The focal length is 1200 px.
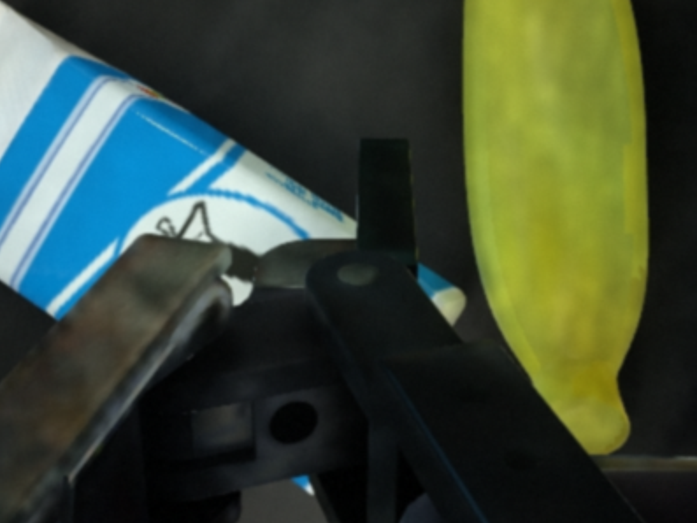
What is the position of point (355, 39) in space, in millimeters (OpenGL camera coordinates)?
(1, 43, -234)

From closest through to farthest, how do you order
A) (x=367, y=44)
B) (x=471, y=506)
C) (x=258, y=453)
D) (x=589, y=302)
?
1. (x=471, y=506)
2. (x=258, y=453)
3. (x=589, y=302)
4. (x=367, y=44)

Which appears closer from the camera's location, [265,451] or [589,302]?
[265,451]

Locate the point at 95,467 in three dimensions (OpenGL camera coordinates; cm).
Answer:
(-2.1, -1.7, -9.9)

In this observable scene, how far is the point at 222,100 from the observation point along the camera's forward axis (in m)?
0.239

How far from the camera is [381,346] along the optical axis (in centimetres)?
11.5

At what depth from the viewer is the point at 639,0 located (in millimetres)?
224

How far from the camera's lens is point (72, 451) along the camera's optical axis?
0.095 metres

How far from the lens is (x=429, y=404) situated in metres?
0.099

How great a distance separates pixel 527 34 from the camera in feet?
0.635

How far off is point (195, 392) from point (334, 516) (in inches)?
0.88

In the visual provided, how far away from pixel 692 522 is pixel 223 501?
5.4 centimetres

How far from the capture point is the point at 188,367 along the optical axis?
0.121 metres

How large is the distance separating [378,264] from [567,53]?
3.13 inches

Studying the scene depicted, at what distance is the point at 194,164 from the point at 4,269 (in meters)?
0.037

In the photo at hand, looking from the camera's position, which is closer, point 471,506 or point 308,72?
point 471,506

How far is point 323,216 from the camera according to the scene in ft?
0.643

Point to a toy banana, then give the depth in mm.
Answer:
(553, 265), 194 mm
